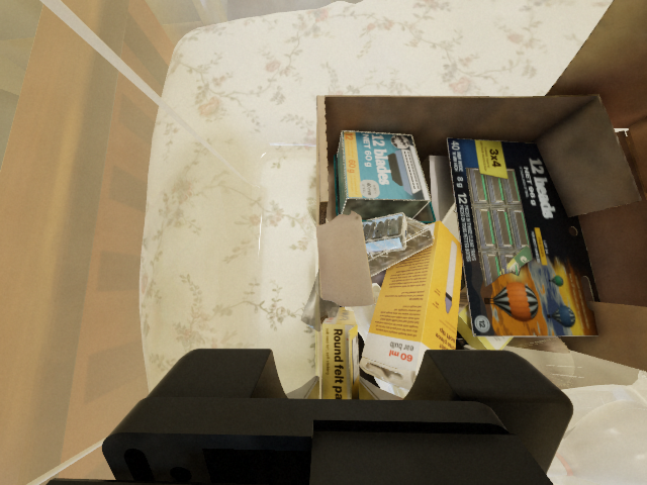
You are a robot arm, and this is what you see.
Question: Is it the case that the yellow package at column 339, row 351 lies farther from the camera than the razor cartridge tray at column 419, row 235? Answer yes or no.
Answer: No.

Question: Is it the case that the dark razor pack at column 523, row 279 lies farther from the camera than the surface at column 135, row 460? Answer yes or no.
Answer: Yes.

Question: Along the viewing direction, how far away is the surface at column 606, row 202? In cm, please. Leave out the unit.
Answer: 17.4

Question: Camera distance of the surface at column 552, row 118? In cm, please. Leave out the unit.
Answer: 19.4

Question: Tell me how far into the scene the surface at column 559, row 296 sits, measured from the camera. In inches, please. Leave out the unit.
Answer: 7.3

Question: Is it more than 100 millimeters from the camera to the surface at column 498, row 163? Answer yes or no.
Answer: Yes.

